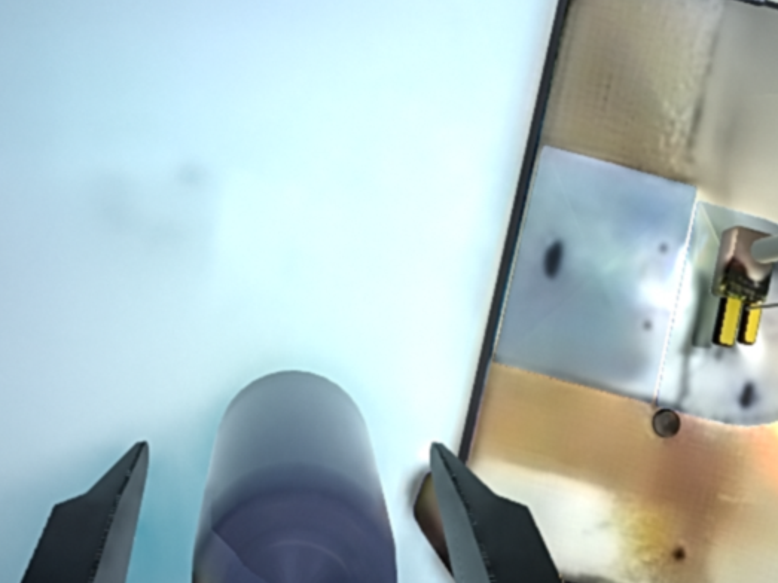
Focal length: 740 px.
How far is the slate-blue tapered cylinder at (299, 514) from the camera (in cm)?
13.3
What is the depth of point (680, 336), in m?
0.219
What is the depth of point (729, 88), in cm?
22.7
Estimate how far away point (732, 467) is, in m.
0.217
